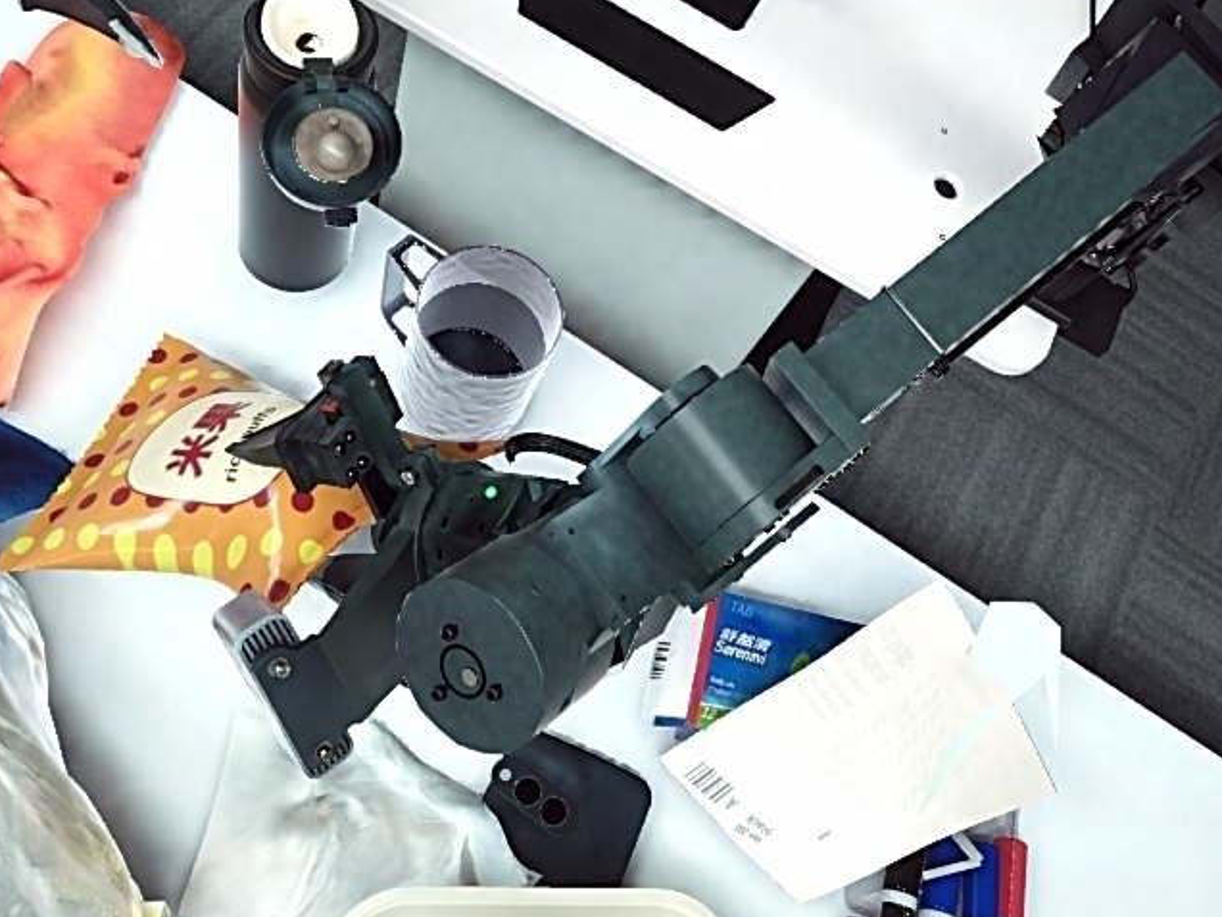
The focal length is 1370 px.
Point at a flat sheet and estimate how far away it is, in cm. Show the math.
Pixel: (796, 785)
Endpoints: (749, 856), (1060, 657)
Size in pixels = √((1060 - 749)² + (856 - 657)²) = 369 px
True size ≈ 18.8 cm
Distance from the camera = focal length · true size / size in pixels = 1370 · 18.8 / 369 = 69.8 cm
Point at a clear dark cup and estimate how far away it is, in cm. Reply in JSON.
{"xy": [462, 318], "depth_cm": 75.0}
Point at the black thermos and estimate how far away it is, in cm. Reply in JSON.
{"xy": [296, 120], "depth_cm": 62.3}
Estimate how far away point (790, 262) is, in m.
1.189
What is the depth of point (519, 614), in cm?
43.1
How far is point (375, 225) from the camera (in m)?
0.832
